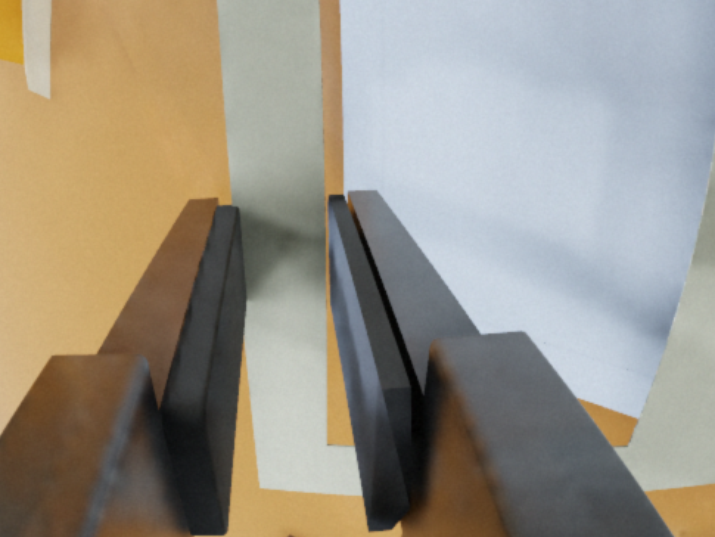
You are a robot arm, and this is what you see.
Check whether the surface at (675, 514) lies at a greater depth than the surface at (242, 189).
Yes.

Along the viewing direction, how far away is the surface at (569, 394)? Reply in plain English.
About 28 mm.

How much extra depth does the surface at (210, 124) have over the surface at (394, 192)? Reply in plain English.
My estimate is 32 mm.

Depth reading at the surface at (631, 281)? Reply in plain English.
It's roughly 119 mm from the lens.

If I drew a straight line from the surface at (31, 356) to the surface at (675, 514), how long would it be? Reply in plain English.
About 444 mm apart.

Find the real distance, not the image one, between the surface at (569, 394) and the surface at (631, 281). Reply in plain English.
About 105 mm.

